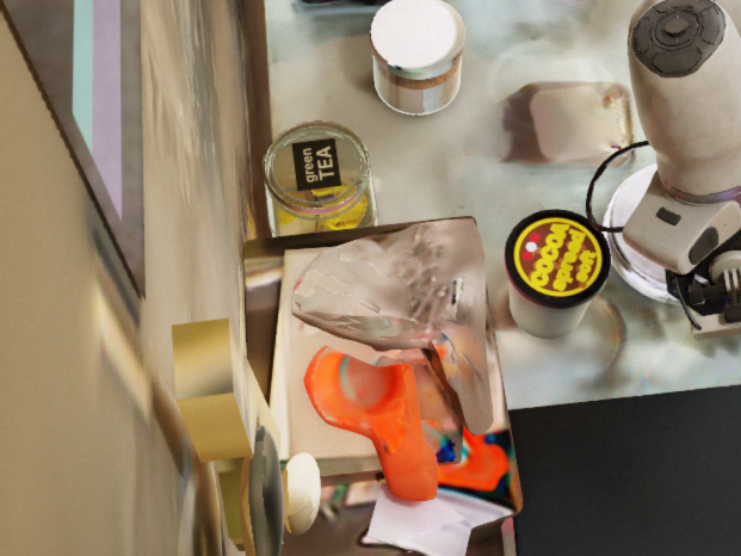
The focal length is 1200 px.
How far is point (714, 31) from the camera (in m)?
0.838
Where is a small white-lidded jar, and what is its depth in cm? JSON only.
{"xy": [387, 84], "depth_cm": 124.2}
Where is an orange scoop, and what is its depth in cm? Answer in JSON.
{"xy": [384, 419], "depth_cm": 95.4}
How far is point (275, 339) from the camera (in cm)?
101.4
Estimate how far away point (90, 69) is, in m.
0.466
